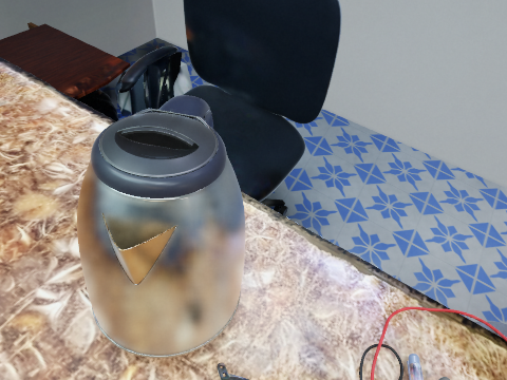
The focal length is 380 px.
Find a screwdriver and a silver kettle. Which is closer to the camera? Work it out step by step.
Screwdriver: at (415, 369), depth ~ 37.8 cm
Silver kettle: at (129, 223), depth ~ 26.6 cm
Depths: 26.6 < 37.8
Closer: silver kettle
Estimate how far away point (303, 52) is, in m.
1.19
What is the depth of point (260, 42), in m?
1.26
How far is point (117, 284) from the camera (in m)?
0.29
